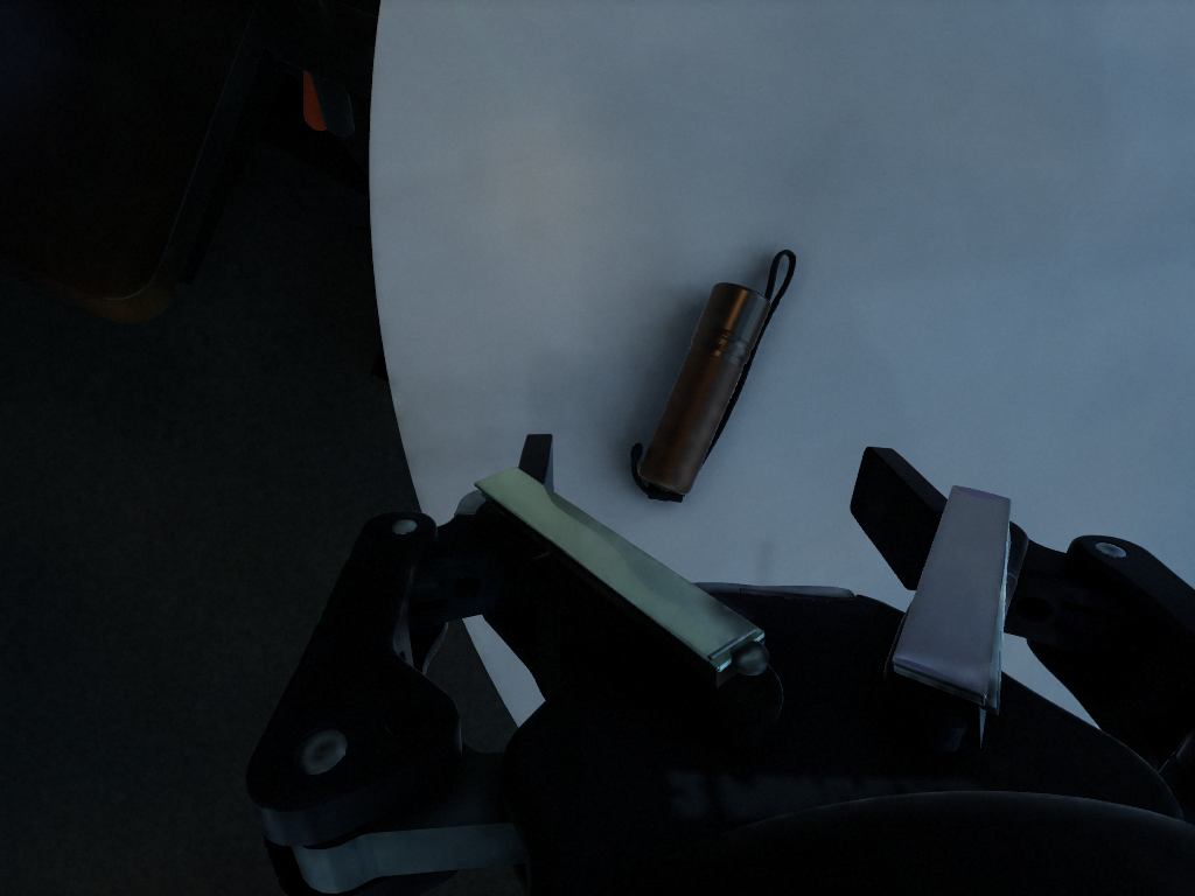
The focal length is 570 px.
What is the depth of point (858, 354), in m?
0.27
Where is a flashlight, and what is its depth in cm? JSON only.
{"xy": [721, 337], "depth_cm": 24.0}
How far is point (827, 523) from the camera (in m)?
0.28
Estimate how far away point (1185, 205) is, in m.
0.28
